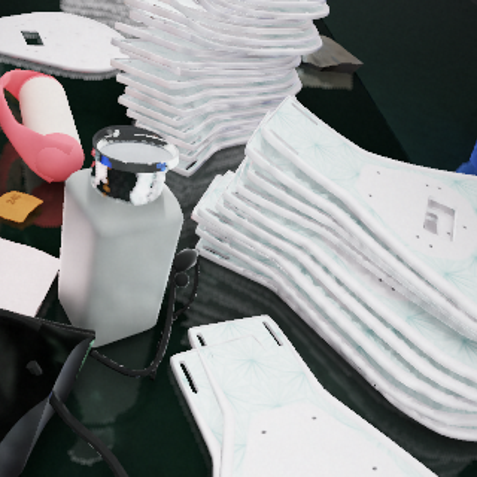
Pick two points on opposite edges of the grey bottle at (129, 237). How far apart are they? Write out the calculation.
Physical span ≈ 6.9 cm
Edge pixels: (62, 233), (177, 240)
Apparent span = √((177 − 62)² + (240 − 233)²) = 115 px
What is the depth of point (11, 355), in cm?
22.6
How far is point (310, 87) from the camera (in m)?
0.745
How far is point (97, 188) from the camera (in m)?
0.267
